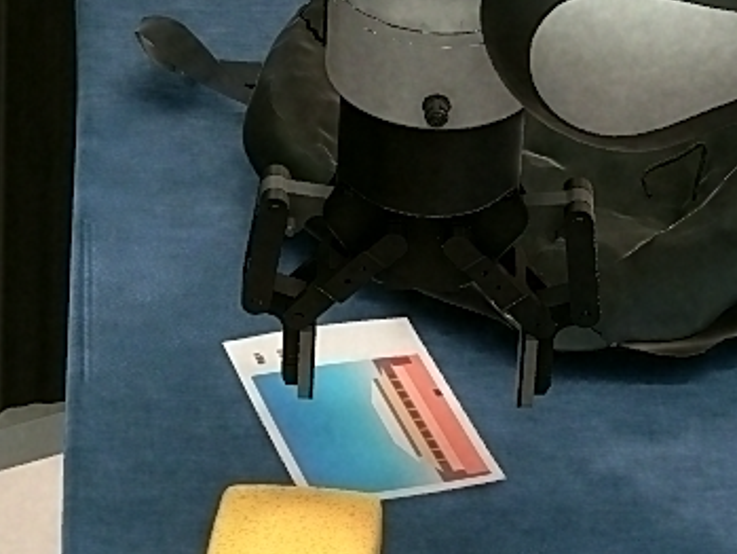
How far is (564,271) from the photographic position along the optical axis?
2527mm

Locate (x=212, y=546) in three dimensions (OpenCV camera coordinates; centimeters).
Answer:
(-6.6, 11.3, 233.7)

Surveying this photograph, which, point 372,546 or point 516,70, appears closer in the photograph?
point 516,70

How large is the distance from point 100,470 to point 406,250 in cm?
23.7

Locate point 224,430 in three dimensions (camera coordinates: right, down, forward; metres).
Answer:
(-0.064, 0.068, 2.464)

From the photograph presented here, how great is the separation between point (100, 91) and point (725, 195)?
0.36 m

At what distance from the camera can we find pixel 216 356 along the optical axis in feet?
8.25

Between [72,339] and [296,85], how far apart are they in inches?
6.72

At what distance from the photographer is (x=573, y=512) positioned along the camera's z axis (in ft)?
7.94

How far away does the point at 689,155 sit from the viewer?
2564 millimetres

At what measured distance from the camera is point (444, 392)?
8.184 feet

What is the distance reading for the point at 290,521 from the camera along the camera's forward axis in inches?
92.55

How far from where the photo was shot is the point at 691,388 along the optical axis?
2.51m

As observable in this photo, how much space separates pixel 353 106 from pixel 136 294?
362mm

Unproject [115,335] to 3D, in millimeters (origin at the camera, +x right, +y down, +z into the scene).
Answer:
(-115, 26, 2528)

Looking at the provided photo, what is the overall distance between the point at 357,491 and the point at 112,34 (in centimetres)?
42.6

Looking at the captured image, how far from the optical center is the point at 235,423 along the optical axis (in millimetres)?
2468

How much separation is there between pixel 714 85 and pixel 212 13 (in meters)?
0.76

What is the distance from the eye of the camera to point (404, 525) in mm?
2405
